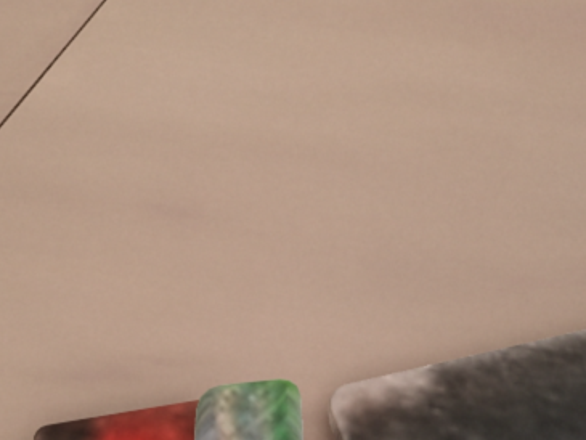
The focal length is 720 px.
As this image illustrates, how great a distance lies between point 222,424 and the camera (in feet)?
0.654

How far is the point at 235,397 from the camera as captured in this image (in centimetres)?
20.5

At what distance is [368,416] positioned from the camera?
0.894 feet

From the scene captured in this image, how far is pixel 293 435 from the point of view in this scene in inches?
7.78

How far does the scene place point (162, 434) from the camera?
25.9cm

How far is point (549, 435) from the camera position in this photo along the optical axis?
0.270 meters

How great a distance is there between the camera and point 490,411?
0.276 metres

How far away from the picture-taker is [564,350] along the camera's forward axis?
0.976 feet
